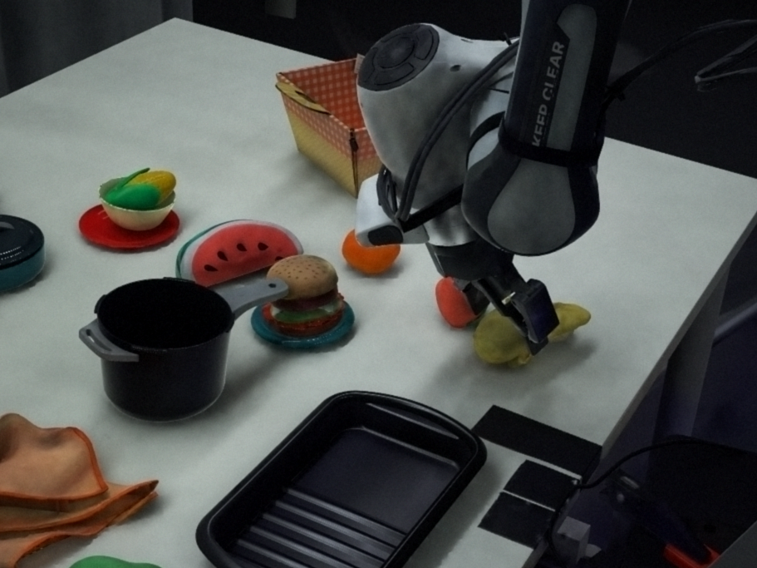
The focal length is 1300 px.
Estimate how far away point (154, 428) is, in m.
1.116
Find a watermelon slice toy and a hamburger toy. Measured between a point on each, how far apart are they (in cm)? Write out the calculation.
Watermelon slice toy: at (254, 245), depth ≈ 132.2 cm
Hamburger toy: at (311, 274), depth ≈ 121.5 cm
Gap in the image plane ≈ 7.5 cm
Depth gap = 132.2 - 121.5 = 10.7 cm
Total distance = sqrt(gap in the image plane^2 + depth gap^2) = sqrt(7.5^2 + 10.7^2) = 13.1 cm
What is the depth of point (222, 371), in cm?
113.1
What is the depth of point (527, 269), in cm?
138.8
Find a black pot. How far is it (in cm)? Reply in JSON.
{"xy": [190, 323], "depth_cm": 118.4}
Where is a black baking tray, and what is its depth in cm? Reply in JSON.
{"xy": [395, 466], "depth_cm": 109.4}
